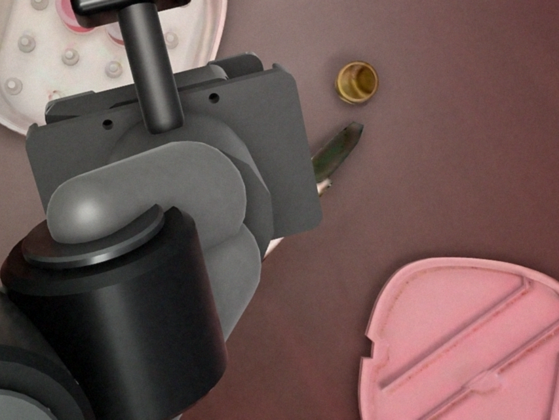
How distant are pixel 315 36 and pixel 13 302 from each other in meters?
0.33

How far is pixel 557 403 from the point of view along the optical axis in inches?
24.25

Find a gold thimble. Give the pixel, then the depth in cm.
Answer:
(360, 83), 61.4 cm

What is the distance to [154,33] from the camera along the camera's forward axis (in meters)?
0.40

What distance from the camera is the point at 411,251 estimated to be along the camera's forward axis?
2.027 feet

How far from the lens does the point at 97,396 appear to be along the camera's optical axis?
32.4 centimetres

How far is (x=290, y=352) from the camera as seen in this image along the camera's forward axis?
611 millimetres

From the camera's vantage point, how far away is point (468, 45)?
62.2 centimetres

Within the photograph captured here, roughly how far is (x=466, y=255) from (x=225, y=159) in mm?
271

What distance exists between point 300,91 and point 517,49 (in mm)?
119

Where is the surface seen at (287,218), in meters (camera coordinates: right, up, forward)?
(0.003, -0.003, 0.451)

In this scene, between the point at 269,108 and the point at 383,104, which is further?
the point at 383,104

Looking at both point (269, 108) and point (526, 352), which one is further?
point (526, 352)

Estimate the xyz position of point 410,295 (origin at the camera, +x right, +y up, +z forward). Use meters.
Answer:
(0.069, -0.045, 0.615)

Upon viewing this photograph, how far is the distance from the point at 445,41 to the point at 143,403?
1.155 ft

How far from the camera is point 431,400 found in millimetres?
615

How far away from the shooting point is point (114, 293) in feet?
1.02

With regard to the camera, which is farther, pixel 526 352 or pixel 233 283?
pixel 526 352
